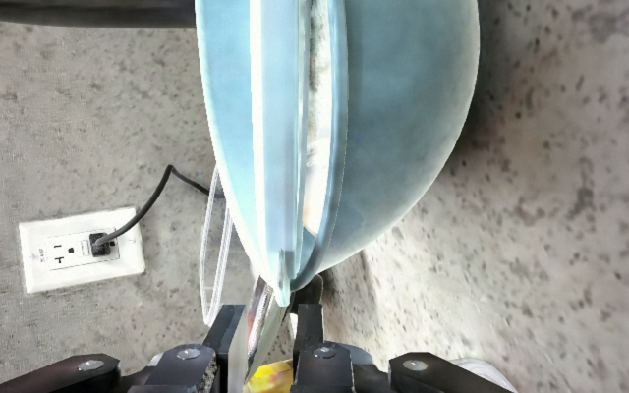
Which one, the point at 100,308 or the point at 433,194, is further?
the point at 100,308

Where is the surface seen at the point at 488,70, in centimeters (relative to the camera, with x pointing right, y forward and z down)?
(7.7, 21.9, -5.5)

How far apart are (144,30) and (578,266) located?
55.2 cm

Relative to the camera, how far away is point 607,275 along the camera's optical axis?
0.588 feet

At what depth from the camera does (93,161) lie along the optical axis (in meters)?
0.549

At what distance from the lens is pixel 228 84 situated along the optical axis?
331mm

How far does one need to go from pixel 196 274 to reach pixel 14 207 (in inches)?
7.78

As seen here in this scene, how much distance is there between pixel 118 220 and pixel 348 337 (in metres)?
0.283

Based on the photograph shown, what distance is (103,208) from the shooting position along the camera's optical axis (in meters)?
0.542

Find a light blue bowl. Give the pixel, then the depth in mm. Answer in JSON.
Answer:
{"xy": [377, 155], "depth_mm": 160}

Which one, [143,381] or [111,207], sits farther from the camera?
[111,207]

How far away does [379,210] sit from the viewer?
0.595 feet

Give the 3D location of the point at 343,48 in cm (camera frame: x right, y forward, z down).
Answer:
(0.8, 13.5, -4.0)

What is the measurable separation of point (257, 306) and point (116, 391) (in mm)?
256

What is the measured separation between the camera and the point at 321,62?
0.313 meters

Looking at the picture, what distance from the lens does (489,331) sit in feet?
0.807

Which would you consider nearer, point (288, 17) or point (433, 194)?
point (288, 17)

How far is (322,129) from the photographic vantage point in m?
0.314
